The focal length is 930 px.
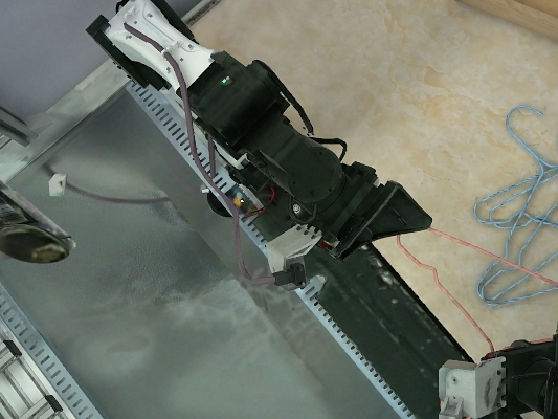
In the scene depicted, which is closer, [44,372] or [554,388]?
[554,388]

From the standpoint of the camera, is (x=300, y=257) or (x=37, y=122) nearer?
(x=300, y=257)

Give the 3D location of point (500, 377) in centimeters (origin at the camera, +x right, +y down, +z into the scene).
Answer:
(24.7, 18.7, 103.2)

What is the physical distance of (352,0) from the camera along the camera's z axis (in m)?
1.500

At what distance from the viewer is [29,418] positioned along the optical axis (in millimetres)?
1437

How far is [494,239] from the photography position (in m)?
1.404

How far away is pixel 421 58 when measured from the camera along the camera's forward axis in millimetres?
1468

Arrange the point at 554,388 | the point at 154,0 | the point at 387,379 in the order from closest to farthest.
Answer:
the point at 554,388 → the point at 154,0 → the point at 387,379

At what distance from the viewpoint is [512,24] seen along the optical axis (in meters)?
1.456

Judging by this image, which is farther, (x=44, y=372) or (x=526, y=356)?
(x=44, y=372)

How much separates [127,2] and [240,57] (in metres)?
0.448

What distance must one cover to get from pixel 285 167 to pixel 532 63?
713 millimetres

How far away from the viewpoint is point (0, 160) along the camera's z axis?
1.543 m

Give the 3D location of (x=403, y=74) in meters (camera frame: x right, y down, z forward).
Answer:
(0.197, -0.213, 1.467)

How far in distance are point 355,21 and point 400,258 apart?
1.276ft

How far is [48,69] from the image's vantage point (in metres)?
1.449

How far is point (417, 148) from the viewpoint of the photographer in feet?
4.739

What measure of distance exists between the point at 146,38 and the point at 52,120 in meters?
0.579

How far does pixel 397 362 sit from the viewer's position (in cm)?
139.4

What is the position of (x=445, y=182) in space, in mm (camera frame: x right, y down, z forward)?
(257, -41, 1429)

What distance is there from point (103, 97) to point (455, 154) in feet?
1.908

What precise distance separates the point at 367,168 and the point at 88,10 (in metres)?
0.598

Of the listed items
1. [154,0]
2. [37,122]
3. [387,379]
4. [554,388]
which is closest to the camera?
[554,388]
